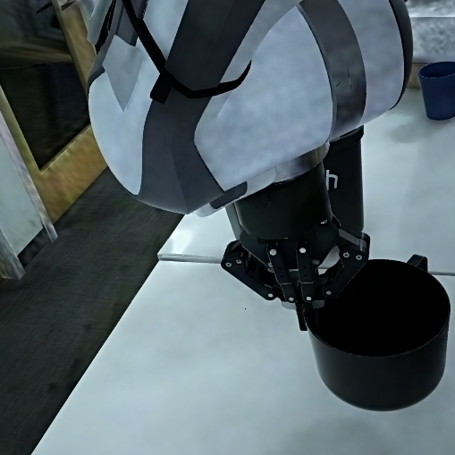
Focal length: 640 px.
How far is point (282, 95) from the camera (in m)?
0.318
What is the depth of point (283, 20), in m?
0.318
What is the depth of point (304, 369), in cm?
72.0
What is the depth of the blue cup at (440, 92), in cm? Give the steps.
Actual size ≈ 10.0 cm
Opposite edges: (440, 61), (440, 120)
Apparent size = 120 − 61 = 59 px
Depth = focal length × actual size ÷ apparent size = 640 × 10.0 ÷ 59 = 108.5 cm
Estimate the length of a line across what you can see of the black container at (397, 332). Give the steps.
Actual size ≈ 12.4 cm
Opposite edges: (312, 353), (449, 318)
Apparent size = √((449 − 312)² + (353 − 318)²) = 141 px
